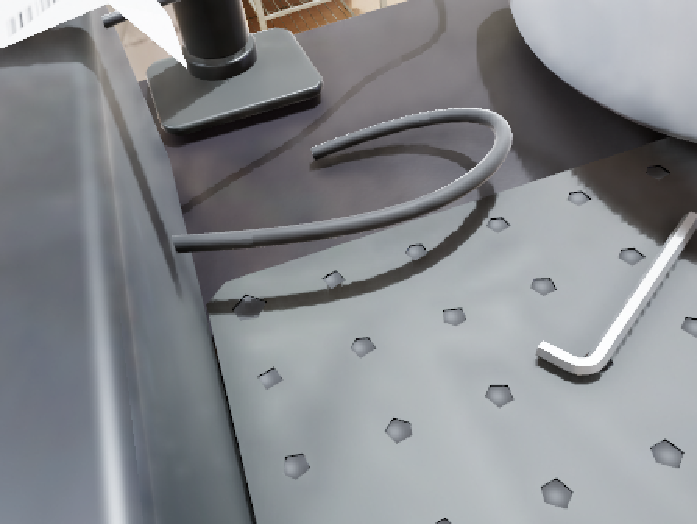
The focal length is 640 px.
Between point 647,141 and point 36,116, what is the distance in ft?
0.639

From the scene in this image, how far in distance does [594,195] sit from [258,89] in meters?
0.142

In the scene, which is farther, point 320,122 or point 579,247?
point 320,122

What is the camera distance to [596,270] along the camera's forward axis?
17.5 centimetres

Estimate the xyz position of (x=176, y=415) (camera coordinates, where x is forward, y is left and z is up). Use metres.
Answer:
(0.100, 0.027, -0.025)

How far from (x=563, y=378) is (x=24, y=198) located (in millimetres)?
123

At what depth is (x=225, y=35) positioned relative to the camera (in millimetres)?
265

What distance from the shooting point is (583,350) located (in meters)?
0.159

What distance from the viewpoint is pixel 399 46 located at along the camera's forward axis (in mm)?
290

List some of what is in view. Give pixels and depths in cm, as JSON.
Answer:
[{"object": "hex key", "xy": [619, 322], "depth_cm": 15.8}]

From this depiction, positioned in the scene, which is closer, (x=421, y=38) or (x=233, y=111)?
(x=233, y=111)

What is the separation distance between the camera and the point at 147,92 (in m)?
0.292

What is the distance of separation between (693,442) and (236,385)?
0.344 feet

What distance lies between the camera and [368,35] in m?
0.300

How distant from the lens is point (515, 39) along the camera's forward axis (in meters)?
0.281

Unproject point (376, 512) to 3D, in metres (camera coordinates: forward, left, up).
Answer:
(0.137, -0.006, -0.054)

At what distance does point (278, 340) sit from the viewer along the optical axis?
6.74 inches

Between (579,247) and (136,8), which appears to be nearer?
(136,8)
